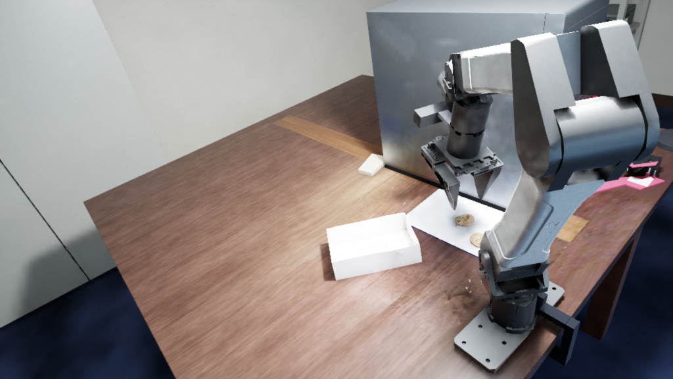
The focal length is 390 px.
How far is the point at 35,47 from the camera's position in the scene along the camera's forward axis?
1.545 meters

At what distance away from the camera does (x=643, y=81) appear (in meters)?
0.318

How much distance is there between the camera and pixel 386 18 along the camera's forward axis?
0.809 metres

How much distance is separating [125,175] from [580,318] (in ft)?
6.785

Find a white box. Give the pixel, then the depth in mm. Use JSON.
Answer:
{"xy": [346, 258], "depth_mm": 788}

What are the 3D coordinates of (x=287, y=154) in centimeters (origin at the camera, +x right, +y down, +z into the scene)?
(-15.4, -10.9, 121.9)

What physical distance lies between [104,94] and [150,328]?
1.417 m

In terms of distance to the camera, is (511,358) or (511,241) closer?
(511,241)

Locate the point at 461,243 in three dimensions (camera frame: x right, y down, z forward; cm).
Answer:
(24.6, 10.7, 76.4)

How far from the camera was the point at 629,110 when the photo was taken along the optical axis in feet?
1.038

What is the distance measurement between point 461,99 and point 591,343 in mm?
1193

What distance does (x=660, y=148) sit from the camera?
91.4 centimetres

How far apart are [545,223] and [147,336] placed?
5.675 feet

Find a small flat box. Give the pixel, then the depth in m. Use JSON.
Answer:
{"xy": [372, 168], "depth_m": 1.041}

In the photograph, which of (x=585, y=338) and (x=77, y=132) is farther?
(x=77, y=132)

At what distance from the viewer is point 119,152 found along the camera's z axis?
1867 millimetres

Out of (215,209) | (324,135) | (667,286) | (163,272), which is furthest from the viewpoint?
(667,286)

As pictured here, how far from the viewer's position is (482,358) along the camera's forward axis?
0.552 metres

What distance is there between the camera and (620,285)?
116.9cm
